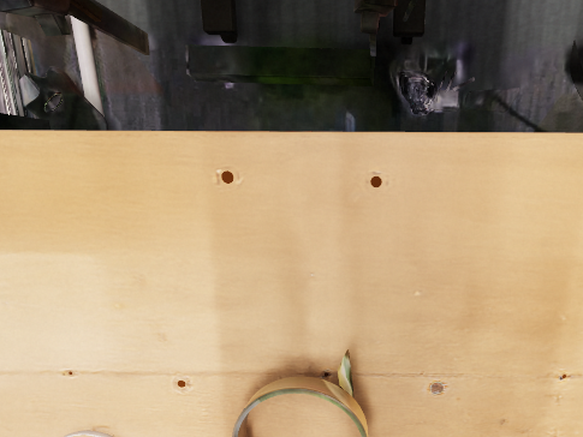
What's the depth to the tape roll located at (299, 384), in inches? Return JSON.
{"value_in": 8.7}
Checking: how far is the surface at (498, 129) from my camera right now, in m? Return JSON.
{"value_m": 0.967}
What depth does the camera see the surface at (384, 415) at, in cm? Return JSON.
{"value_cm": 23.0}
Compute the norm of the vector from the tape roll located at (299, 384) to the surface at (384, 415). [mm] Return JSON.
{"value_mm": 61}
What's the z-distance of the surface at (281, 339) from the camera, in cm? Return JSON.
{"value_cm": 23.8}
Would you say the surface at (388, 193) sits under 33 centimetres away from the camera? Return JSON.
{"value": true}
